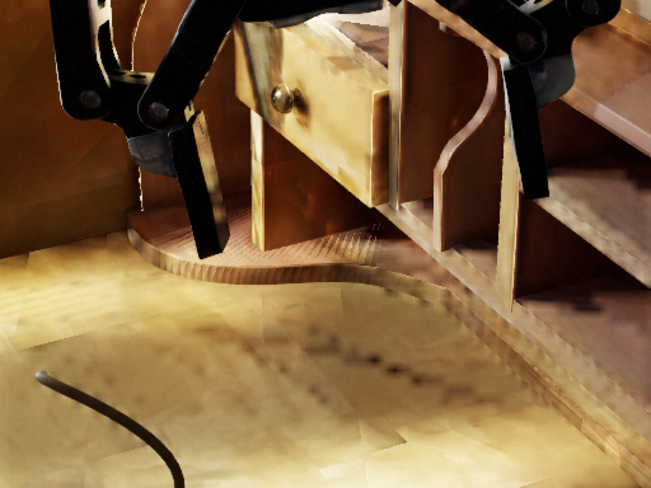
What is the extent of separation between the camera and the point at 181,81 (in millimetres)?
478

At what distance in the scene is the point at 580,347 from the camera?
101.7cm

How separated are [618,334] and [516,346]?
0.258 metres

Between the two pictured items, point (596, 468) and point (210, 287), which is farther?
point (210, 287)

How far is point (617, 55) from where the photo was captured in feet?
2.772

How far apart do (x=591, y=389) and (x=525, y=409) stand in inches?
9.50

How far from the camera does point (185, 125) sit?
486 mm

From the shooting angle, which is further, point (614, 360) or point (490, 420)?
point (490, 420)

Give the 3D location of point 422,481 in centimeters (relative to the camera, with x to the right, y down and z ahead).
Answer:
(6.4, 15.7, 117.3)

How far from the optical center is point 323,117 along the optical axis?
1.214m

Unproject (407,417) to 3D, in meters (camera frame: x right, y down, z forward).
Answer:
(0.057, 0.121, 1.238)

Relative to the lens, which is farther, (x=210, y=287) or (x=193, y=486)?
(x=210, y=287)

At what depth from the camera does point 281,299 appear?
4.529ft

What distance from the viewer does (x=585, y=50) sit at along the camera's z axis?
86.0 cm

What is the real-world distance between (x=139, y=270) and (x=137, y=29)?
0.192m

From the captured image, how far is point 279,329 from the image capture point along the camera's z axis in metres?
1.341

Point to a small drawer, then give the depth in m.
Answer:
(287, 70), 1.248 m

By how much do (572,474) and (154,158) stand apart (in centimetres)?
74.1
